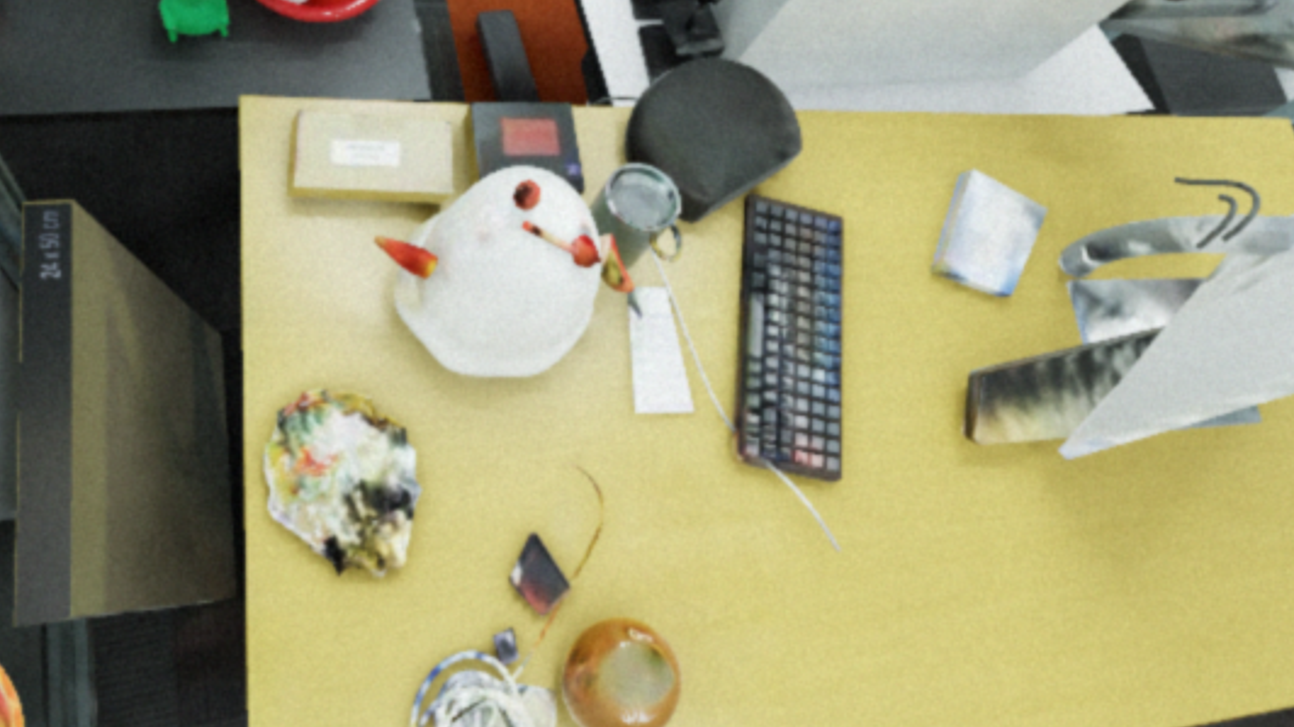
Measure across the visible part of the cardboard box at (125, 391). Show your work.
True size ≈ 42.5 cm
Opposite edges: (125, 248), (125, 612)
Size in pixels = 612 - 248 = 364 px
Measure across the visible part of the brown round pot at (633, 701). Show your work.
True size ≈ 10.8 cm
Opposite edges: (561, 680), (681, 680)
Size in pixels = 681 - 561 = 120 px
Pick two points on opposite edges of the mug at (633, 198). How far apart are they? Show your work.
True size ≈ 9.9 cm
Opposite edges: (628, 162), (642, 254)
Size in pixels = sqrt((642 - 628)^2 + (254 - 162)^2) = 93 px
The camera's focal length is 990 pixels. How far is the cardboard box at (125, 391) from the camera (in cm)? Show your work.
Distance from the camera = focal length * true size / size in pixels = 990 * 42.5 / 364 = 115.6 cm
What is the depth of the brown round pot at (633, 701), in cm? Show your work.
Distance from the camera = focal length * true size / size in pixels = 990 * 10.8 / 120 = 89.1 cm
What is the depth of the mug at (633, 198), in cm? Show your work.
Distance from the camera = focal length * true size / size in pixels = 990 * 9.9 / 93 = 105.4 cm
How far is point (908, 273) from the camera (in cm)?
122.9
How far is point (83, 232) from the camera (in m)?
1.082
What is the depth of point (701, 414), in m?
1.083
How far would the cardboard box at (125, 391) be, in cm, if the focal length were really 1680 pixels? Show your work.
Distance from the camera = focal length * true size / size in pixels = 1680 * 42.5 / 364 = 196.2 cm
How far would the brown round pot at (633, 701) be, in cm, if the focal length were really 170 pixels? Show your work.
Distance from the camera = focal length * true size / size in pixels = 170 * 10.8 / 120 = 15.3 cm
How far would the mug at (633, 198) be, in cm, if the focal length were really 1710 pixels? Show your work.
Distance from the camera = focal length * true size / size in pixels = 1710 * 9.9 / 93 = 182.0 cm
